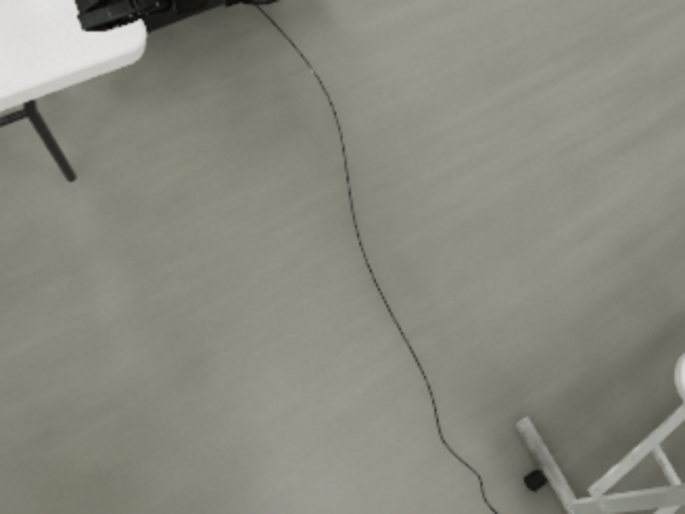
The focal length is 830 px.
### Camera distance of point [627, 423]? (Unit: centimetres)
206 cm

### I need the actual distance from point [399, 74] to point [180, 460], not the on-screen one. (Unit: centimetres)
116 cm

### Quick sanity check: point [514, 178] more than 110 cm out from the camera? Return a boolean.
True

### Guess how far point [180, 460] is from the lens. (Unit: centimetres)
172 cm

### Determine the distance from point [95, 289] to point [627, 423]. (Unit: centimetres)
137 cm

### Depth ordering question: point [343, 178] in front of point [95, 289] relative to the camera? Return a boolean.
False

